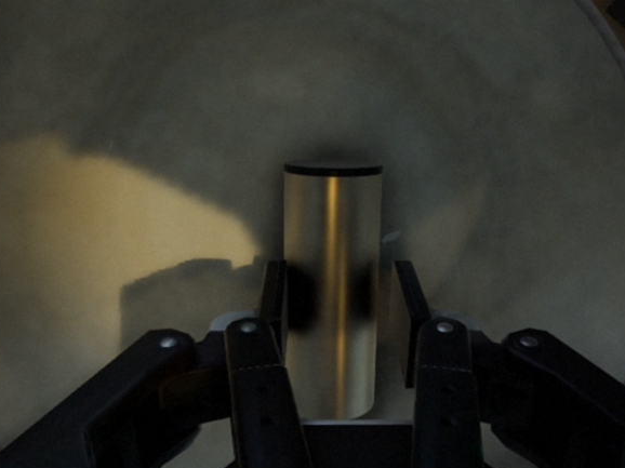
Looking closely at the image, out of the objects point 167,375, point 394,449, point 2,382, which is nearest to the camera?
point 394,449

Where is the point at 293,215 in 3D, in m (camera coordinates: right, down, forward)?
(-0.006, -0.005, 0.176)

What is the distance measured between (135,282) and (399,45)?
118 millimetres

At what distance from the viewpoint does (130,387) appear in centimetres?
12.3

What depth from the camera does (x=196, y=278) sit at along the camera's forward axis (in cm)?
20.5

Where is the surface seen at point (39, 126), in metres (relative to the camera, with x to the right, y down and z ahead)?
(-0.079, -0.031, 0.171)

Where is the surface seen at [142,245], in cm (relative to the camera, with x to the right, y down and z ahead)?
(-5.8, 0.4, 20.2)

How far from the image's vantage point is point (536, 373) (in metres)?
0.130

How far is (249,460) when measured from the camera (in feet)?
0.323

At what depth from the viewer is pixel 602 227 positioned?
160mm

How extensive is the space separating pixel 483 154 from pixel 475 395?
10.2cm

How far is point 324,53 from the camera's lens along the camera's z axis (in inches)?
7.47

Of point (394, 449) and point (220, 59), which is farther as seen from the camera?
point (220, 59)

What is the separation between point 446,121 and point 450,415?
113 mm

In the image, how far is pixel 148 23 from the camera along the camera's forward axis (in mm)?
176

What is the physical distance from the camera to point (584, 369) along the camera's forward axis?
0.128 meters

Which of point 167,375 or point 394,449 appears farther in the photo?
point 167,375

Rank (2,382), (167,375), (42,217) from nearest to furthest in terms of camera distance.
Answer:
(167,375) < (2,382) < (42,217)

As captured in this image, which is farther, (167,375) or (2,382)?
(2,382)

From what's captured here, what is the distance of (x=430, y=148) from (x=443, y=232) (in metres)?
0.029

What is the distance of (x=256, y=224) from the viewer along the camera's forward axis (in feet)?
0.659

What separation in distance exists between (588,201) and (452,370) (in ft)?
0.246

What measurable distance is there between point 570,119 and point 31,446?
0.489ft
